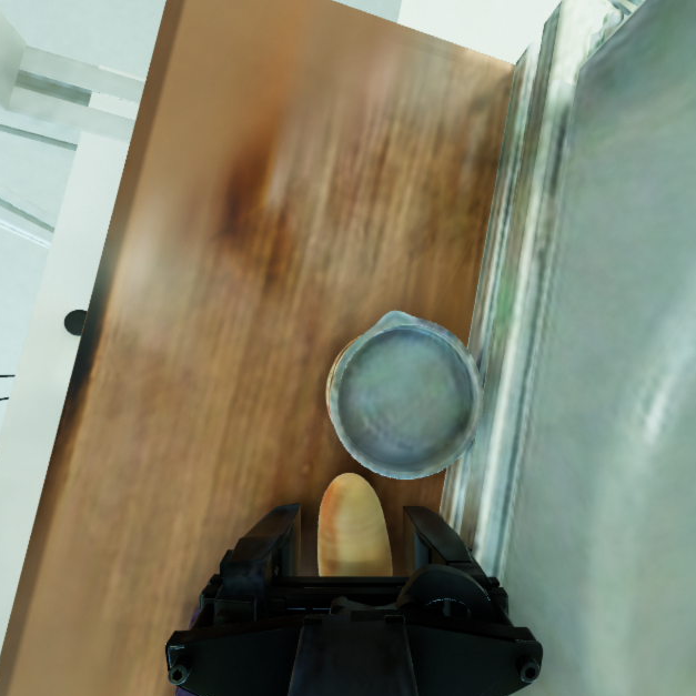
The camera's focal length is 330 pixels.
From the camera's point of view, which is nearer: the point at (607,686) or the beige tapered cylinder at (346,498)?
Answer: point at (607,686)
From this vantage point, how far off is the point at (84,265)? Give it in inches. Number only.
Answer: 6.6
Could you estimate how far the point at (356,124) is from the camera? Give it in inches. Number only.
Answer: 6.8
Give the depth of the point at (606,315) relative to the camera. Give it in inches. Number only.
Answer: 4.2
